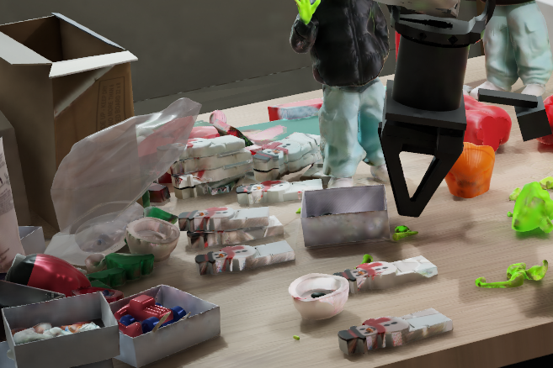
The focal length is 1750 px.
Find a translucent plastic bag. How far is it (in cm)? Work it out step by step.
Location: (110, 172)
Edge pixels: (70, 149), (145, 192)
Size in the image = sqrt((145 - 70)^2 + (192 - 149)^2) = 86 px
Real size: about 7.5 cm
Distance = focal length * real size / size in the image = 1750 * 7.5 / 86 = 152.6 cm
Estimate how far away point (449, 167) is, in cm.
143.6
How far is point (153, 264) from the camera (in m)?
1.473
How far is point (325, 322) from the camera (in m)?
1.301
